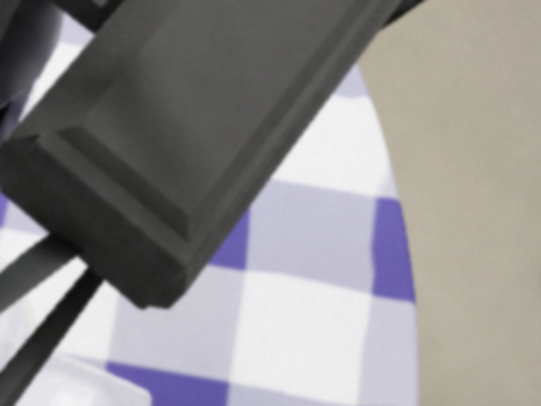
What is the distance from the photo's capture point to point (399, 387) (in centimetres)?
68.5

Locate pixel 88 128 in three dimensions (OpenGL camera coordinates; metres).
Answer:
(-0.033, 0.013, -0.379)

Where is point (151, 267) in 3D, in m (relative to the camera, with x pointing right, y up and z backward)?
(-0.022, -0.012, -0.384)

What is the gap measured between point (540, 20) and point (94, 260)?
150.8cm

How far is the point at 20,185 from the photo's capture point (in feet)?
1.268

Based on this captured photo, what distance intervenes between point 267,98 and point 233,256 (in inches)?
12.07

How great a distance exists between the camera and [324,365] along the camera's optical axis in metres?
0.685

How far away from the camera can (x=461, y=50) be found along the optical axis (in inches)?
71.89

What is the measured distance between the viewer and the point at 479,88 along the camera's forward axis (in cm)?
180.1

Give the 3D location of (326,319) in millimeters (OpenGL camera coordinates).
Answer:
(18, -38, -697)

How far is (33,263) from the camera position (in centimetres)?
38.6

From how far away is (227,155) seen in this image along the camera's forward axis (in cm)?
39.1

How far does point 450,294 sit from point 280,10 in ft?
4.123

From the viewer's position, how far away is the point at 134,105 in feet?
1.266

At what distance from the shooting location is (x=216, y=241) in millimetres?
391
